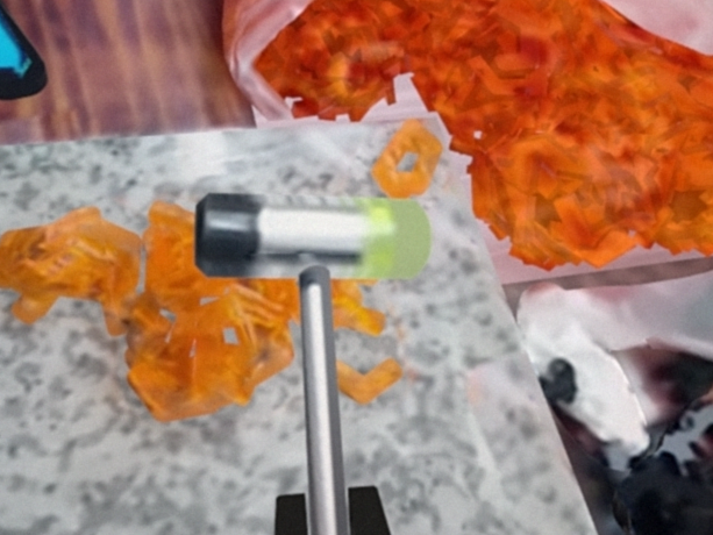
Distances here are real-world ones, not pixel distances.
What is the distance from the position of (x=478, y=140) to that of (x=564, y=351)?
0.110 m

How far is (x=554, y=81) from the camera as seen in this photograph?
1.090 feet

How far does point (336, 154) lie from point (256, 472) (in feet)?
0.471

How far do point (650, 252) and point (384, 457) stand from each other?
0.192m

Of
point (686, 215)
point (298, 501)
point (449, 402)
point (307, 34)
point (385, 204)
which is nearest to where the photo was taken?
point (298, 501)

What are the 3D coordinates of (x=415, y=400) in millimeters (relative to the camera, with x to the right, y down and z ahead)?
(23, 51, 274)

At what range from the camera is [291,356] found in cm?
25.7

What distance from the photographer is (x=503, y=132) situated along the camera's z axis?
33.0 cm

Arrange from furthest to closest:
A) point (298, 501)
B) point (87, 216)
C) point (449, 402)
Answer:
1. point (449, 402)
2. point (87, 216)
3. point (298, 501)

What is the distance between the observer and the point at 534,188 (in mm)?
316

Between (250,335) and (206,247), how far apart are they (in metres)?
0.075

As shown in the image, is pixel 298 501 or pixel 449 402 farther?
pixel 449 402

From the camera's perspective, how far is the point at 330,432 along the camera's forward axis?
7.08 inches

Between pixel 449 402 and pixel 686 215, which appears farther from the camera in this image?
pixel 686 215

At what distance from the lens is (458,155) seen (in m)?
0.362

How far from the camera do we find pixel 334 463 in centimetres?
17.7

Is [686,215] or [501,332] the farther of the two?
[686,215]

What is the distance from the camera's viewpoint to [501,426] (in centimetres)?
27.9

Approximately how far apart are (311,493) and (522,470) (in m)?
0.126

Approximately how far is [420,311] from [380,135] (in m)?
0.088

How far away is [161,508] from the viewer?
23.2cm

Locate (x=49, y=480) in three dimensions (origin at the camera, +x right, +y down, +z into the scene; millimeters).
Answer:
(-102, 71, 226)

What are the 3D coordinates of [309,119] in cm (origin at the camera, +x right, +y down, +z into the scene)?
(-2.4, -7.6, 34.8)
